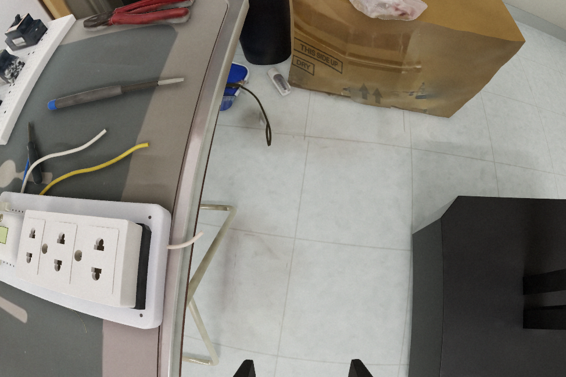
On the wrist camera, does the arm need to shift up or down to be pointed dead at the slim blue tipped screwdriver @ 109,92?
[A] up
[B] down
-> A
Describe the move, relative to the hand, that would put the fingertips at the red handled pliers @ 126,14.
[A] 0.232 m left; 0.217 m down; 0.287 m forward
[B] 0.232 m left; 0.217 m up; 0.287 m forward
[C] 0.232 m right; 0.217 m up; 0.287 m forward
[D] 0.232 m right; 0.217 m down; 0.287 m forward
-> B
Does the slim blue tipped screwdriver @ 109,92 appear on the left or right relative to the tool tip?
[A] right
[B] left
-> B
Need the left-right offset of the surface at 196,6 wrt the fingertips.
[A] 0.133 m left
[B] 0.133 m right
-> A
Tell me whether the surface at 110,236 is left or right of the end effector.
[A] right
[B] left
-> B
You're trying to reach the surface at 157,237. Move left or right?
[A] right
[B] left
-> B
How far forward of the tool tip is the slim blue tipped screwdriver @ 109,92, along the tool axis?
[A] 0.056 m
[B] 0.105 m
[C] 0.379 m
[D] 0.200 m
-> D
